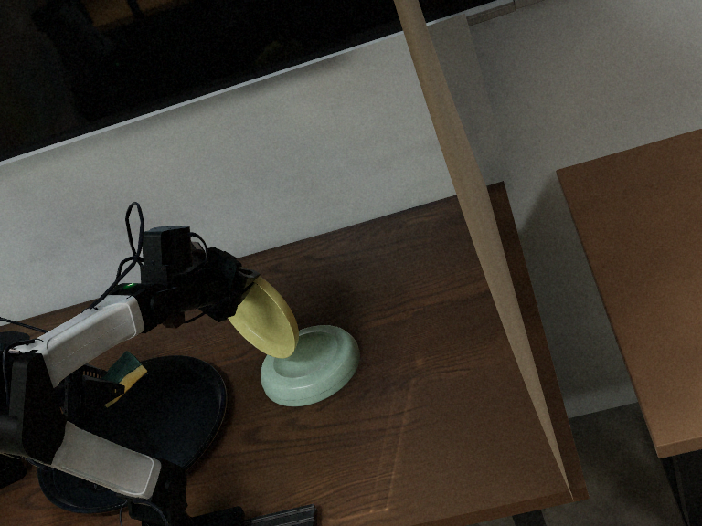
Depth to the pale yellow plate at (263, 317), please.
Approximately 5.2 ft
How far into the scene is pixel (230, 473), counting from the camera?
Approximately 5.0 ft
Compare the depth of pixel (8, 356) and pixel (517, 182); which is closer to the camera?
Pixel (8, 356)
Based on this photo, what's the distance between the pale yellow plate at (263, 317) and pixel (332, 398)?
Approximately 0.6 ft
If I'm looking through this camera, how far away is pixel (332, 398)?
Approximately 5.2 ft
